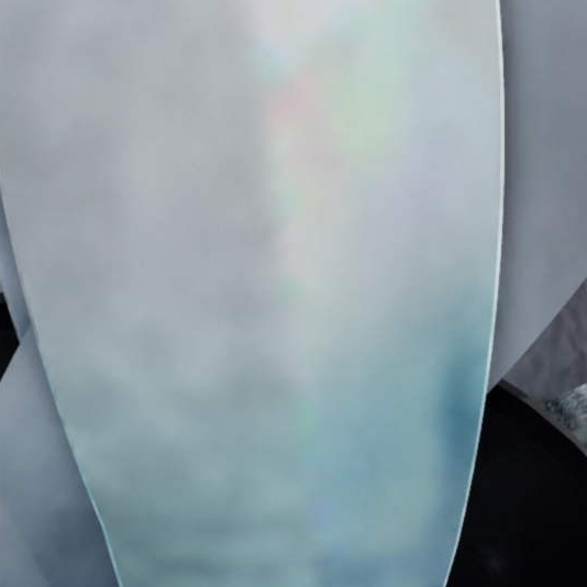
the curved metal blade seen at (254, 236) vs pixel (564, 453) closest: The curved metal blade seen at (254, 236).
the curved metal blade seen at (254, 236) ↔ pixel (545, 538) distance: 9.5 cm.
camera-to-pixel (37, 466) distance: 6.7 cm.
pixel (64, 500) range from camera: 7.0 cm.
pixel (120, 441) camera range: 6.1 cm.
point-to-point distance pixel (64, 500)–pixel (37, 466): 0.7 cm.
pixel (449, 135) depth estimate: 5.0 cm.
